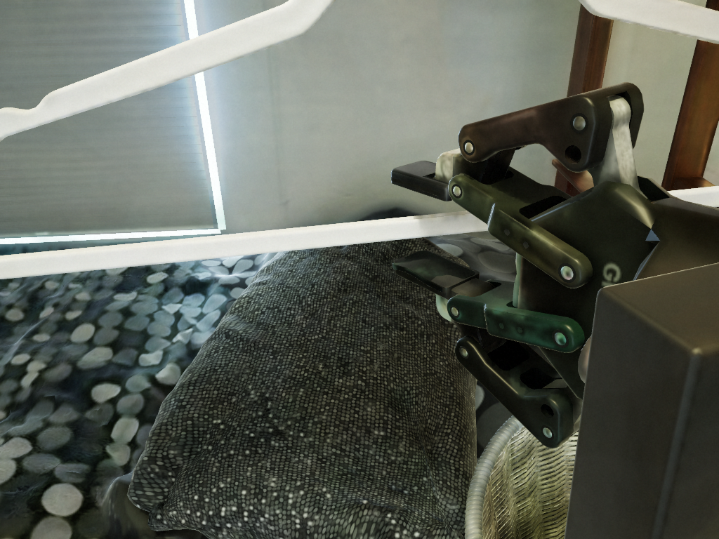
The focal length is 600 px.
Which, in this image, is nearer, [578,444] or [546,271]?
[578,444]

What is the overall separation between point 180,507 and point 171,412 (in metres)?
0.12

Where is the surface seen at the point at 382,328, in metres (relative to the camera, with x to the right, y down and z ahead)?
(0.031, 0.080, 0.810)

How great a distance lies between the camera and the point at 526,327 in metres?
0.22

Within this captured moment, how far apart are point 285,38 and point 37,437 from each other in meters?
0.80

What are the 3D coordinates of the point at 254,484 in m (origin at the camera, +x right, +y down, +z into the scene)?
(-0.115, 0.237, 0.658)

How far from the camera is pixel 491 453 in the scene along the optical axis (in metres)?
0.47

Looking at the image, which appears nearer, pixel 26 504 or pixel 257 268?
pixel 26 504

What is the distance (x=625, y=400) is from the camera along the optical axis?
95mm

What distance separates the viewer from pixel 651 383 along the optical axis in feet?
0.29

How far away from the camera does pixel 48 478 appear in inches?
30.25

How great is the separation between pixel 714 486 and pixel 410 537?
57.5 cm

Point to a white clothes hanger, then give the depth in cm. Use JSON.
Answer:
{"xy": [144, 257], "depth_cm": 26.4}

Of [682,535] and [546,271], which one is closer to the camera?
[682,535]

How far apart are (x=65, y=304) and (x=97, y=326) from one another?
126 millimetres

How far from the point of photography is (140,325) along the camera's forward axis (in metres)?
1.09

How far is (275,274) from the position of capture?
96.9 centimetres

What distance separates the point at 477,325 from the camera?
24.9cm
